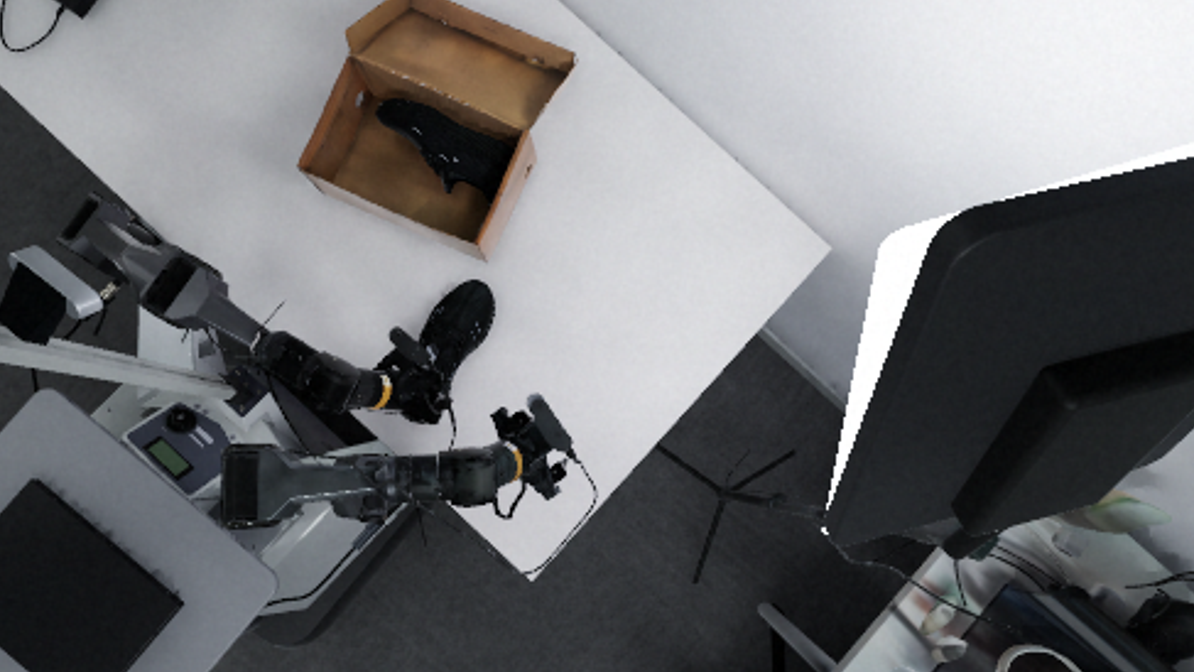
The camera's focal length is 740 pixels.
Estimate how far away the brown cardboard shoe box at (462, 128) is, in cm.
118.4
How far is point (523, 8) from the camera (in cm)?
135.2
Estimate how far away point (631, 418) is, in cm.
130.9
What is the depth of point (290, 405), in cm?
173.0
